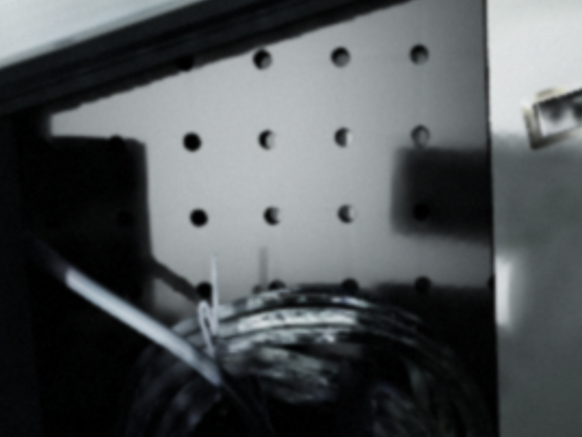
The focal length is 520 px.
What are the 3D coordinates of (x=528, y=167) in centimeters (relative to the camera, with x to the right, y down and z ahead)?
(5.7, -1.2, 11.7)

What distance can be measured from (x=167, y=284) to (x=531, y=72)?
13.6 cm

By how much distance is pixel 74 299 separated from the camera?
19.8cm

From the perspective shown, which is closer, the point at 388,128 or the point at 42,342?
the point at 388,128

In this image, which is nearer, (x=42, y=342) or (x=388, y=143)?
(x=388, y=143)

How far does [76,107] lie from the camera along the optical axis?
190 mm

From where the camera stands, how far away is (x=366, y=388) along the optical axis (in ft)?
0.52

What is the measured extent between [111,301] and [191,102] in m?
0.07

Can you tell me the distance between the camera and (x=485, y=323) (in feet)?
0.56

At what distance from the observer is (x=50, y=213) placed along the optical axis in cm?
19.6

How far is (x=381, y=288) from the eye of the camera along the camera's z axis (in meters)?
0.18

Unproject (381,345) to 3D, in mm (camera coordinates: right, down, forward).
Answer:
(29, 40, 158)

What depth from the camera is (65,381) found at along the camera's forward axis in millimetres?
202

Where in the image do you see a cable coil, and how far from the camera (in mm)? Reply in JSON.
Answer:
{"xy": [249, 364], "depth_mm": 171}

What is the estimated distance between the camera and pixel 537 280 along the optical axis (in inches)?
4.69

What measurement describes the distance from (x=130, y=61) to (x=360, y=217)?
84 millimetres
